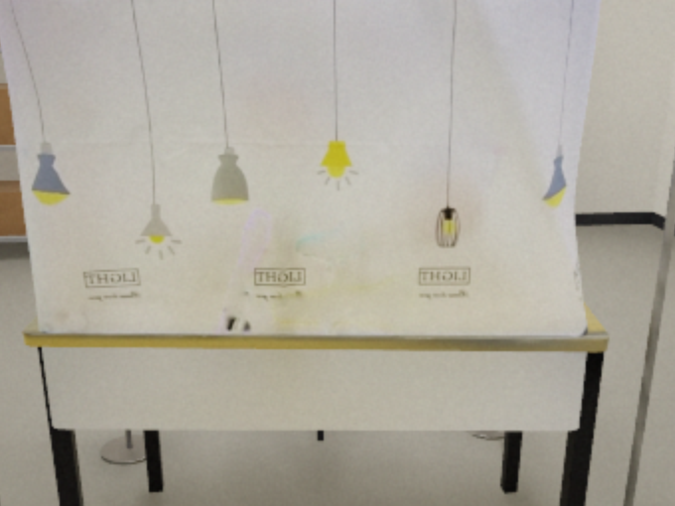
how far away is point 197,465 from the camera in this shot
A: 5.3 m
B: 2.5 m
B
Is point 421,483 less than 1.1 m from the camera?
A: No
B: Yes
A
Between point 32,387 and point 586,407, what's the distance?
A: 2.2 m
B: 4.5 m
A
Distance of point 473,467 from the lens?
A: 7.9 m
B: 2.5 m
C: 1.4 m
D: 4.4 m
B
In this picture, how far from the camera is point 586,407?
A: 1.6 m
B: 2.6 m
A
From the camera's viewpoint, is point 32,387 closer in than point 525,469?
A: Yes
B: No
B
